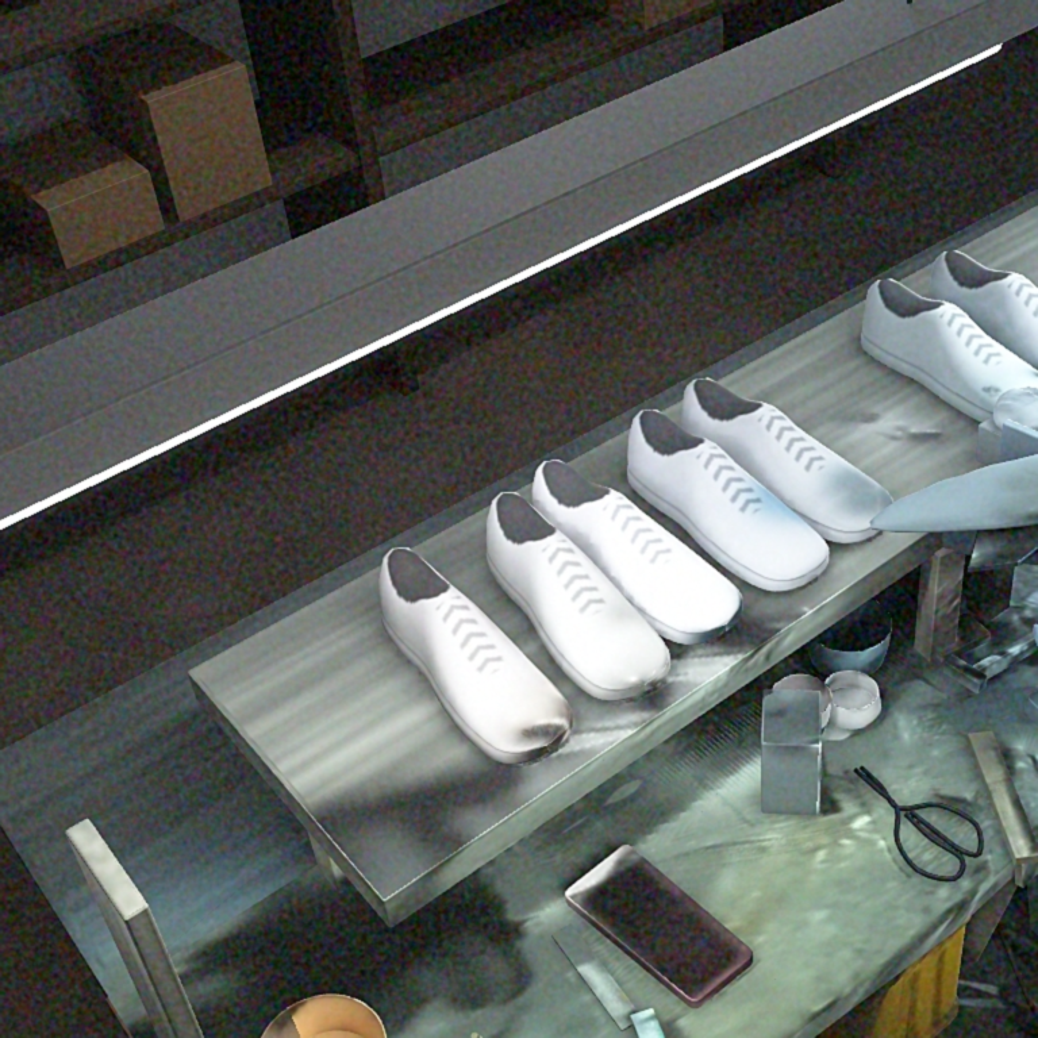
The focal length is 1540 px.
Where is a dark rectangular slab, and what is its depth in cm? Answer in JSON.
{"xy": [653, 912], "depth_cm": 154.0}
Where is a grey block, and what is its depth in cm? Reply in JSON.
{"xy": [799, 765], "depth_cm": 158.0}
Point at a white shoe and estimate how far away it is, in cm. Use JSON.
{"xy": [769, 542], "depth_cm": 160.8}
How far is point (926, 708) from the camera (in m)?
1.73
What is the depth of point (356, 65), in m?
2.90
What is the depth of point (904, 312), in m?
1.85
